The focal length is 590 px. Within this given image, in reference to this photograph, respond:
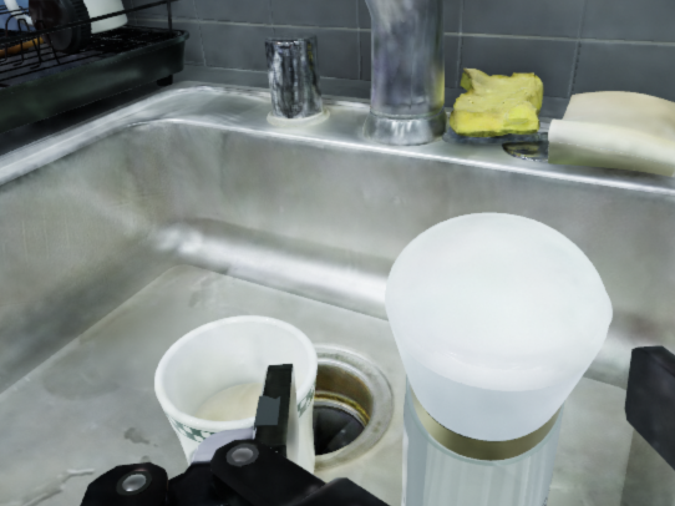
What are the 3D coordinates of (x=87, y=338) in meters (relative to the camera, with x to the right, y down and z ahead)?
(-0.199, 0.068, 0.464)

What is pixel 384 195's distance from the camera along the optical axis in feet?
1.480

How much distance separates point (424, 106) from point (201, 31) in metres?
0.340

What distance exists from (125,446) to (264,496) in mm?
320

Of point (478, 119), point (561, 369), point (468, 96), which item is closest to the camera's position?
point (561, 369)

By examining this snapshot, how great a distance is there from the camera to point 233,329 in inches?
13.51

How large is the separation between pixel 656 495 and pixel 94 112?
1.744ft

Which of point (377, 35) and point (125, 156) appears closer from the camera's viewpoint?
point (377, 35)

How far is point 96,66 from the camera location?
1.693 feet

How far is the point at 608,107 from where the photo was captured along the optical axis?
0.402 metres

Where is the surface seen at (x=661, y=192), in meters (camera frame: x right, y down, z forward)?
(0.191, -0.035, 0.356)

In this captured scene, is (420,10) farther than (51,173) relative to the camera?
No

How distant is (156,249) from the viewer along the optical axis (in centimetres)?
55.8

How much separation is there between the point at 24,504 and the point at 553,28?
509 millimetres

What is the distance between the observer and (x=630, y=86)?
0.485 m

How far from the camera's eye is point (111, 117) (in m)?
0.525

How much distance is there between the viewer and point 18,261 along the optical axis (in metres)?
0.446
